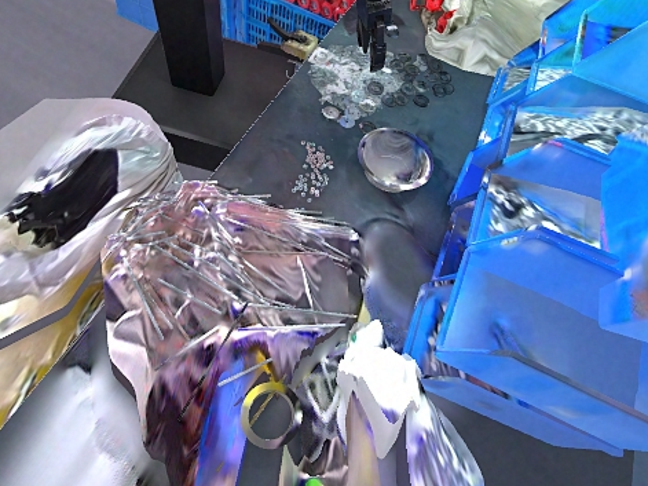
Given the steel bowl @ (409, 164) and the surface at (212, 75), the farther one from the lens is the surface at (212, 75).
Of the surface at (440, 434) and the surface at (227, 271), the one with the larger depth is the surface at (227, 271).
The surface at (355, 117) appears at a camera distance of 40.5 inches.
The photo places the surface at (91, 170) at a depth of 38.1 inches.
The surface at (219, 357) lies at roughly 26.1 inches from the camera.
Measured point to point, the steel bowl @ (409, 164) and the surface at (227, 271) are 21.4 inches apart.
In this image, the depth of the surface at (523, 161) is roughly 28.4 inches.
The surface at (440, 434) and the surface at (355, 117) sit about 30.5 inches from each other.
